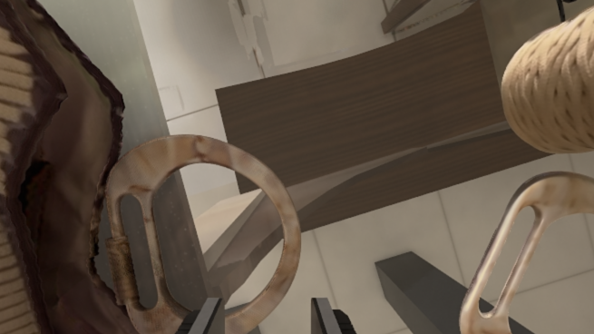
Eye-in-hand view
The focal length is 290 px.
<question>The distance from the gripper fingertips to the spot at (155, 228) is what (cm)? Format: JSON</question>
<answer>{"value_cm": 12.8}</answer>
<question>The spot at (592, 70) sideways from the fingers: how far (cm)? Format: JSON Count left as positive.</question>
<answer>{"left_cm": -16.8}</answer>
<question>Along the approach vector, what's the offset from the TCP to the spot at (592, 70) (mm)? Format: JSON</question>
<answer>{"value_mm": 33}</answer>
